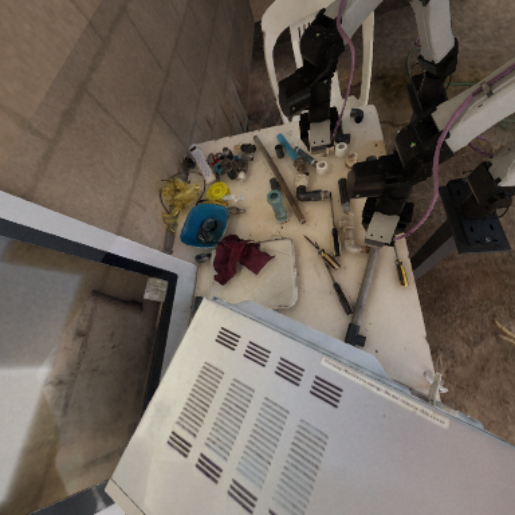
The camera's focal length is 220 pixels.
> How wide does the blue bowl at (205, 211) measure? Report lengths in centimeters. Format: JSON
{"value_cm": 15.5}
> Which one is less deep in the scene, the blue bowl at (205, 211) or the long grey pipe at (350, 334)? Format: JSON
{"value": "long grey pipe"}
